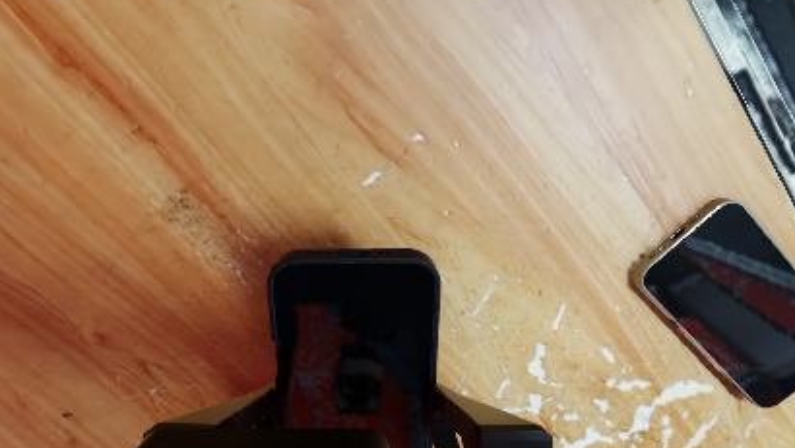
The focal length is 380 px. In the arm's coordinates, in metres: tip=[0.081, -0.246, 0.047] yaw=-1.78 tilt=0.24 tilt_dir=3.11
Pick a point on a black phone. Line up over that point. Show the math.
Black phone: at (759, 350)
Spot straight below the gripper: (356, 392)
Error right in the image ≈ 0.254 m
Error up in the image ≈ -0.015 m, ignoring height (the point only appears above the landing spot because of the viewpoint)
Image right, in the arm's axes = (cos(yaw), sin(yaw)) = (cos(-1.78), sin(-1.78)) = (-0.208, -0.978)
Image up, in the arm's axes = (-sin(yaw), cos(yaw)) = (0.978, -0.208)
Move = error right * image right + error up * image up = 0.254 * (-0.208, -0.978) + (-0.015) * (0.978, -0.208) = (-0.068, -0.245) m
Target = tip + move = (0.081, -0.246) + (-0.068, -0.245) = (0.013, -0.491) m
Length of the move = sqrt((-0.068)^2 + (-0.245)^2) = 0.254 m
Lined up already (within 0.02 m)? 0.254 >= 0.02, so no
